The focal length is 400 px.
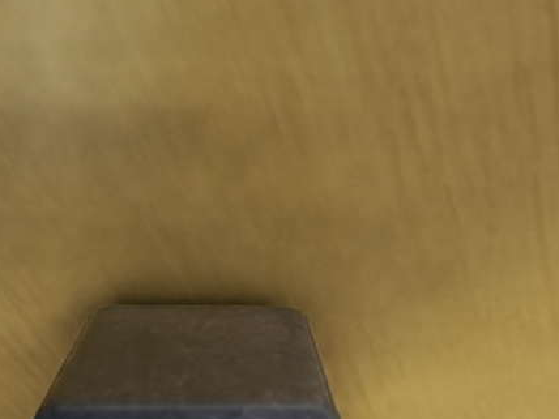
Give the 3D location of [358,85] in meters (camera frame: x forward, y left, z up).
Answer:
(0.078, -0.014, 0.023)

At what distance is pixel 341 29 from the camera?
7.4cm

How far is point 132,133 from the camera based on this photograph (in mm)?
75

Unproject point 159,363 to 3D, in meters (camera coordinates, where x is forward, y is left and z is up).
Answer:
(0.066, 0.021, -0.027)

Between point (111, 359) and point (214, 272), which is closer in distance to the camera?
point (111, 359)

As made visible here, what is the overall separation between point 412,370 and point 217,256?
2.41 inches

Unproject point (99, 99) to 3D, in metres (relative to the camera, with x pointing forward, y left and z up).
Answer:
(0.072, 0.034, 0.021)

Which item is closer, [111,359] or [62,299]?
[111,359]

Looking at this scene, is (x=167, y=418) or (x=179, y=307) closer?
(x=167, y=418)

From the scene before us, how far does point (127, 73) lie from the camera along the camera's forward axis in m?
0.07

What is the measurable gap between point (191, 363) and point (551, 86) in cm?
8.5

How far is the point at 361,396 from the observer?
109 mm

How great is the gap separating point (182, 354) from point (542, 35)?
0.09 m

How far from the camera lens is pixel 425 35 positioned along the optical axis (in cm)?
7.7

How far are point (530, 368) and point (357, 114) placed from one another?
8.5cm

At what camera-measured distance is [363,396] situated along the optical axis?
10.9 cm

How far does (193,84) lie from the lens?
7.3cm

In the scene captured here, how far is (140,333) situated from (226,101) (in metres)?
0.05

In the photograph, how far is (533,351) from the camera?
0.11m

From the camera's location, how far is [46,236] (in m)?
0.08

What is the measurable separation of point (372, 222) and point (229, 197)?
0.104ft
